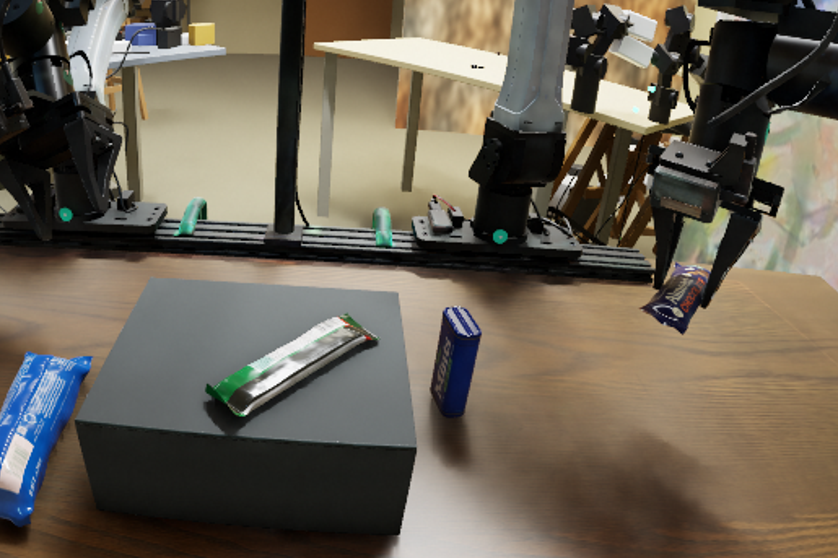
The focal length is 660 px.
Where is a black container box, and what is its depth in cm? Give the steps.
Pixel: (170, 347)
Edges: (88, 395), (412, 415)
Size in pixels = sqrt((412 - 88)^2 + (415 - 395)^2) = 325 px
True size: about 20.0 cm
Distance from the camera = focal length * true size / size in pixels = 660 * 20.0 / 325 = 40.6 cm
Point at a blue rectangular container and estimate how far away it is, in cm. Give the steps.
Pixel: (458, 381)
Edges: (446, 418), (464, 307)
Size in pixels = sqrt((464 - 446)^2 + (418 - 307)^2) = 112 px
True size: about 8.9 cm
Distance from the camera = focal length * true size / size in pixels = 660 * 8.9 / 112 = 52.4 cm
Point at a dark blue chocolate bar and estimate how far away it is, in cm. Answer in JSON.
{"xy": [684, 295], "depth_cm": 41.2}
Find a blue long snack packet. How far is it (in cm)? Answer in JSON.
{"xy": [38, 435], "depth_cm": 41.9}
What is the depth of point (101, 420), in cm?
36.7
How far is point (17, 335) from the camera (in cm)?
57.8
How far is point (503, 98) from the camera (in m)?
0.652
